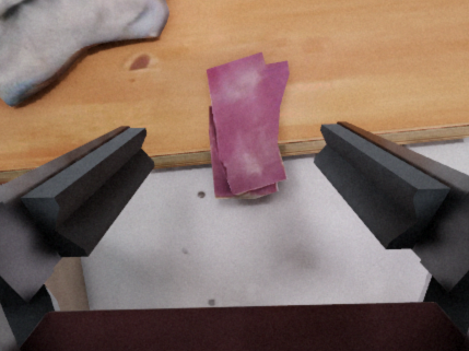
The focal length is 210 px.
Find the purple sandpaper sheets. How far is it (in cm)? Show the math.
Pixel: (251, 119)
Edge pixels: (247, 57), (252, 198)
Size in the image = √((252 - 247)² + (198 - 57)²) = 141 px
True size ≈ 10.8 cm
Distance = focal length × true size / size in the image = 210 × 10.8 / 141 = 16.1 cm
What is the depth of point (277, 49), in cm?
16.2
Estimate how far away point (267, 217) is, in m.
0.19
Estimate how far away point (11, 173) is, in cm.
17.0
